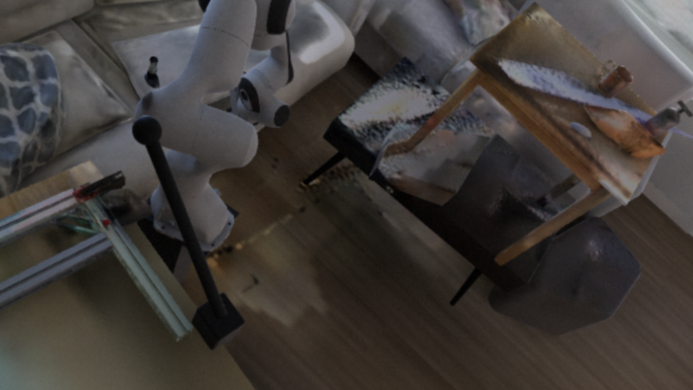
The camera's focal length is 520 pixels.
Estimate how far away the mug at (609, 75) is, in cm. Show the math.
Actual size ≈ 10.9 cm
Edge pixels: (601, 64), (621, 91)
Size in the image = √((621 − 601)² + (91 − 64)²) = 34 px
Distance from the camera = focal length × actual size ÷ size in the image = 520 × 10.9 ÷ 34 = 166.7 cm
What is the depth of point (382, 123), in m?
2.031
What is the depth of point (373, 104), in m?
2.058
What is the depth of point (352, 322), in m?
2.119
